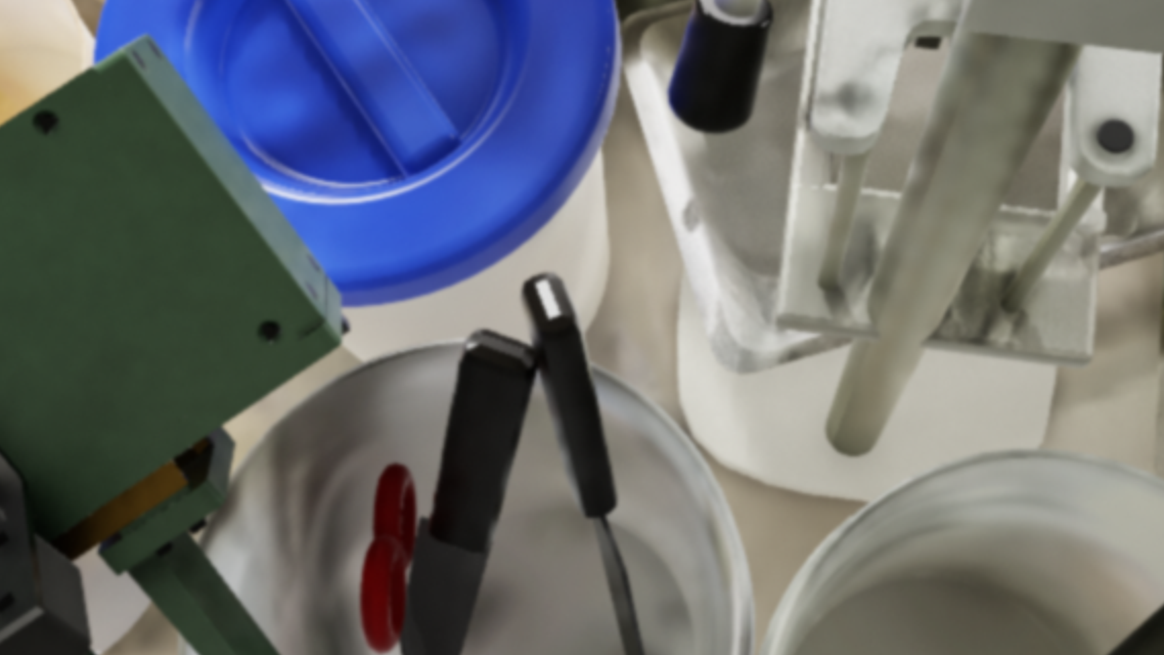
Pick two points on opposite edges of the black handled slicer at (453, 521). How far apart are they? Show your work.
True size ≈ 2.4 cm
Endpoints: (430, 515), (494, 532)
Size in pixels = √((494 - 430)² + (532 - 515)²) = 66 px
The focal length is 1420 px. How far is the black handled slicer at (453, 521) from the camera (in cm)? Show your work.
Depth = focal length · true size / size in pixels = 1420 · 2.4 / 66 = 51.6 cm
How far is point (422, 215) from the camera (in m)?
0.46
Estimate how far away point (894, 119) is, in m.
0.72
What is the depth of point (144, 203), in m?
0.27
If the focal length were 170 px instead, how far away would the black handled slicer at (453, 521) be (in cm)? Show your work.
Depth = focal length · true size / size in pixels = 170 · 2.4 / 66 = 6.2 cm
